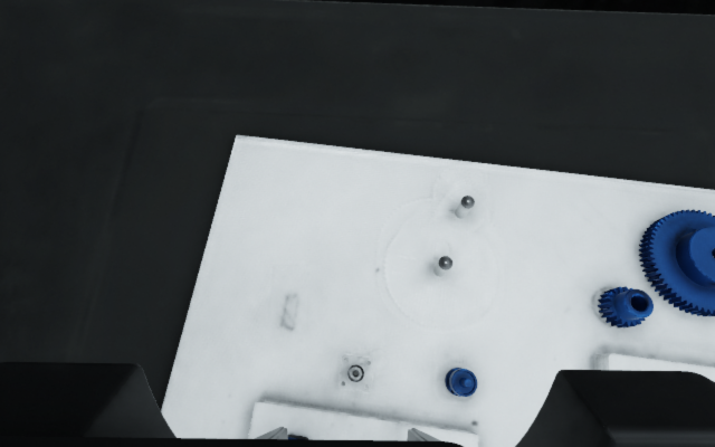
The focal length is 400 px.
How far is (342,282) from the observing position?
0.787ft

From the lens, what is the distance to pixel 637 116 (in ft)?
0.936

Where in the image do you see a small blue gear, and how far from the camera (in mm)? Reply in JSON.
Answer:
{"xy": [621, 313], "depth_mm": 220}

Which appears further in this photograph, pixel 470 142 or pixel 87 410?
pixel 470 142

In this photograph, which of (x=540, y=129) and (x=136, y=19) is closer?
(x=540, y=129)

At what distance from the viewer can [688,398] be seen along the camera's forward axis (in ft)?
0.153

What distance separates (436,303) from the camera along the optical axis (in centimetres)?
23.5

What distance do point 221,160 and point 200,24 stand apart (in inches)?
4.89

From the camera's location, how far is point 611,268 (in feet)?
0.794

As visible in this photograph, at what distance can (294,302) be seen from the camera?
0.774 feet

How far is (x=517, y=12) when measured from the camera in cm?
31.8

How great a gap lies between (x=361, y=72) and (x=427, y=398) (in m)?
0.225

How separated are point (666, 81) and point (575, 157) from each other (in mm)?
100

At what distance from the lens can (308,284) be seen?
0.240 m

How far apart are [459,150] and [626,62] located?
0.493 feet

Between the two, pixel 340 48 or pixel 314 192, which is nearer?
pixel 314 192

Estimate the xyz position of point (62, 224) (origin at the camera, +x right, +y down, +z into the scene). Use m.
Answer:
(-0.190, 0.000, 0.260)

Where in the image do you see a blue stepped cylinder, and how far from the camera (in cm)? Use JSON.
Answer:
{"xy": [467, 379], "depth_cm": 20.1}

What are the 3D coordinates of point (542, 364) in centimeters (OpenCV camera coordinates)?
(10.2, 7.8, 22.4)
